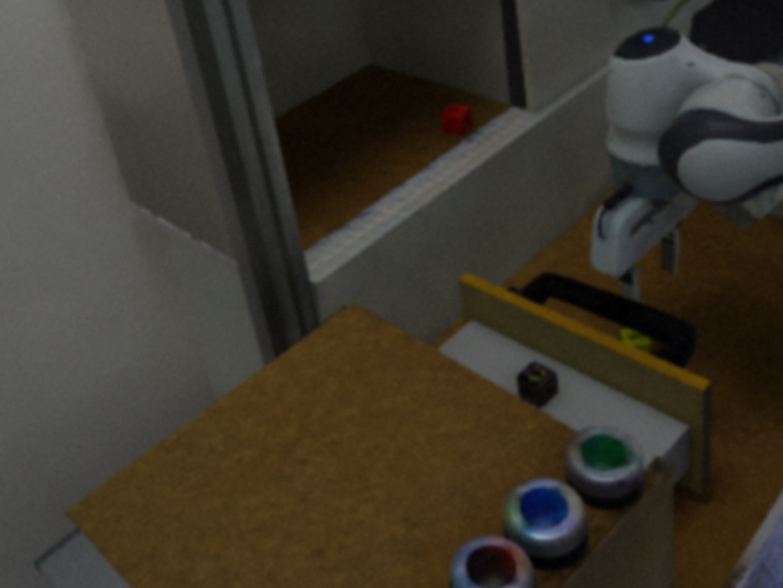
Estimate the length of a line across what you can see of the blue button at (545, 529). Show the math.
Physical span: about 7.6 cm
Opposite edges: (545, 478), (545, 569)
Span in pixels = 569 - 478 = 91 px
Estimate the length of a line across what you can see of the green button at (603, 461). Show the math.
Physical span: about 7.4 cm
Opposite edges: (603, 426), (603, 509)
Span in pixels = 509 - 426 = 83 px
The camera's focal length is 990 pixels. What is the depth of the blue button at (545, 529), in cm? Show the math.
Depth = focal length * physical span / span in pixels = 990 * 7.6 / 91 = 82.7 cm
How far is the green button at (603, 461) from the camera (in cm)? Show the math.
Depth = focal length * physical span / span in pixels = 990 * 7.4 / 83 = 88.3 cm
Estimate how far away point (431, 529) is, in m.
0.91
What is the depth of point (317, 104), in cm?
161.0
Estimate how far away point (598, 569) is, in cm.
87.5
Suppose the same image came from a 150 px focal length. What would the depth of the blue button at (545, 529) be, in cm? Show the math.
Depth = focal length * physical span / span in pixels = 150 * 7.6 / 91 = 12.5 cm
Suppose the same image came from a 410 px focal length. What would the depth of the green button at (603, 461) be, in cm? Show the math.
Depth = focal length * physical span / span in pixels = 410 * 7.4 / 83 = 36.6 cm
